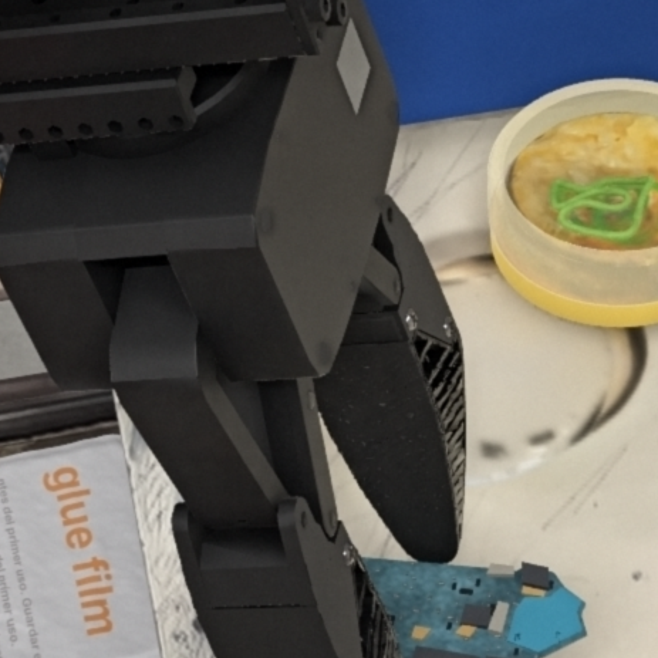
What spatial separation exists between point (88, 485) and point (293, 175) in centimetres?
31.0

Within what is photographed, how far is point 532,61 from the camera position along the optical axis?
32.78 inches

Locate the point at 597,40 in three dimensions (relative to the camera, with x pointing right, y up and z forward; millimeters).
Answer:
(71, 76, 831)

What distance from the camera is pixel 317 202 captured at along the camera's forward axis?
1.936 ft

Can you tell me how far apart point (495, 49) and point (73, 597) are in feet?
0.610

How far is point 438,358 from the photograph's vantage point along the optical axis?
27.26 inches

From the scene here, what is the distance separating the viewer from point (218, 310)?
57.6 cm

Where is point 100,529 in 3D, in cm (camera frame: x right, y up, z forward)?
(-6.3, -5.5, 86.3)

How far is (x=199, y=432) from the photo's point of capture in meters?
0.590

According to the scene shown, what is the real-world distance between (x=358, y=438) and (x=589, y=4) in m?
0.176

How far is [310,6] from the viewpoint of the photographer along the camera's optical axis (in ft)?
1.785

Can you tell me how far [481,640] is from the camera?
0.704m

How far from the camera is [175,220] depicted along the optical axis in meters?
0.566

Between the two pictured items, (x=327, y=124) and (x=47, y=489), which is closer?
(x=327, y=124)

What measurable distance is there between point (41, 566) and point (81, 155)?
0.953 feet
